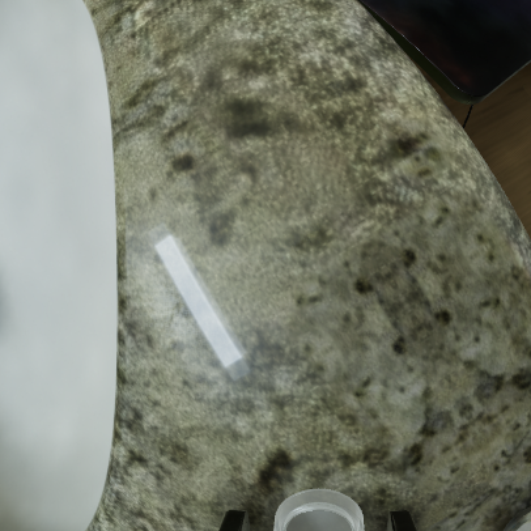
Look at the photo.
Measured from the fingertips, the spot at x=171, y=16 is 19.7 cm away.
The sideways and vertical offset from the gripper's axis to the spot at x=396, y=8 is 6.1 cm to the right and 29.4 cm up.
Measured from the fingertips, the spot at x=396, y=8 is 32.4 cm away.
